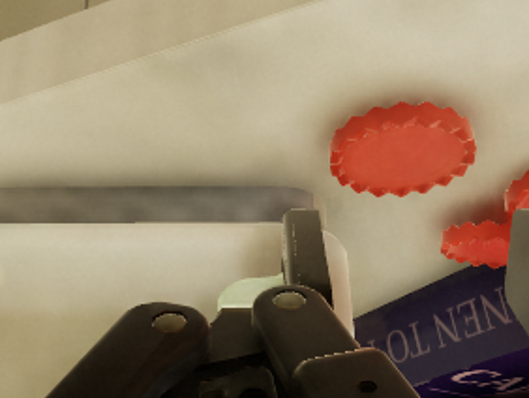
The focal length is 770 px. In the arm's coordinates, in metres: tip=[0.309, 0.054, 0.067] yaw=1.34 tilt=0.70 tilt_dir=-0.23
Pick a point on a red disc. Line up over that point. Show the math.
Red disc: at (411, 145)
Where the gripper would land: (401, 168)
Gap right in the picture: about 0.001 m
Gap up in the picture: about 0.009 m
Picture right, in the arm's axes = (cos(yaw), sin(yaw)) = (cos(1.34), sin(1.34)) = (0.229, 0.973)
Picture up, in the arm's axes = (-sin(yaw), cos(yaw)) = (-0.973, 0.229)
Move = gap right * picture right + gap up * picture up = 0.001 * (0.229, 0.973) + 0.009 * (-0.973, 0.229) = (-0.009, 0.003) m
New position = tip + move = (0.309, 0.054) + (-0.009, 0.003) = (0.300, 0.057) m
Length of the move = sqrt((-0.009)^2 + 0.003^2) = 0.009 m
Lined up before moving (within 0.02 m)? 0.009 < 0.02, so yes
